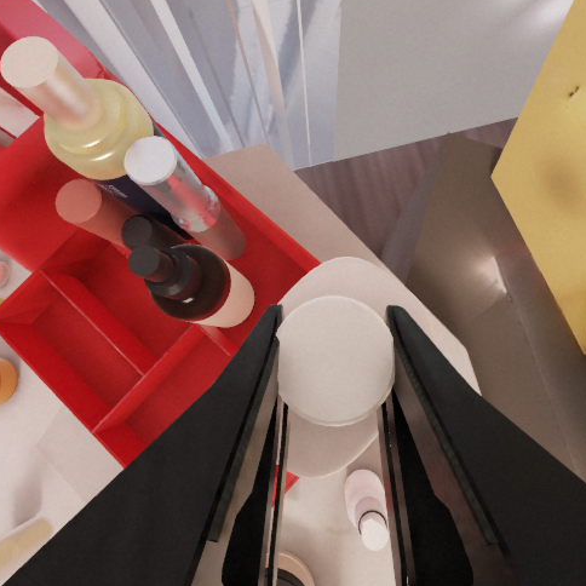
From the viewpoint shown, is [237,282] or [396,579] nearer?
[396,579]

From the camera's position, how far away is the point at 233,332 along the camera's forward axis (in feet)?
1.059

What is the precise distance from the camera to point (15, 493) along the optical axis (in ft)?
1.512

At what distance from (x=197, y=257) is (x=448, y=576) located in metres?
0.175

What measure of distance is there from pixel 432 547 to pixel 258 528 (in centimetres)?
3.3

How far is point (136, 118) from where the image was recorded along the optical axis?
0.644 ft

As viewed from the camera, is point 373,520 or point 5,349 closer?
point 373,520

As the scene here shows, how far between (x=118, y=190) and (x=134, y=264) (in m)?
0.075

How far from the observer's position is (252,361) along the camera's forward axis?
0.076 metres

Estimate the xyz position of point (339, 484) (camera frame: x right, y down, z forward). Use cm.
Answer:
(4.8, 19.3, 43.5)

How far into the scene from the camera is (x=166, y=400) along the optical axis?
321mm

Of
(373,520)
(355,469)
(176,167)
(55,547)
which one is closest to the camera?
(55,547)

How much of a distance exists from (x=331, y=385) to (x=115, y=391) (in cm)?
28.6

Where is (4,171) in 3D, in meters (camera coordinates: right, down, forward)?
(-0.157, -0.067, 0.232)

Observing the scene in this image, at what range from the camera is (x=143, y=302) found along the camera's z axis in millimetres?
331

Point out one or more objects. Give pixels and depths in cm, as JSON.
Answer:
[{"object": "dark bottle", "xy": [211, 300], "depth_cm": 22.1}, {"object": "clear capped bottle", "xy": [217, 235], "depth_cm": 26.7}]

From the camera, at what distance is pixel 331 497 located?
434mm

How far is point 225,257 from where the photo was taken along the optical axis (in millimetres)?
317
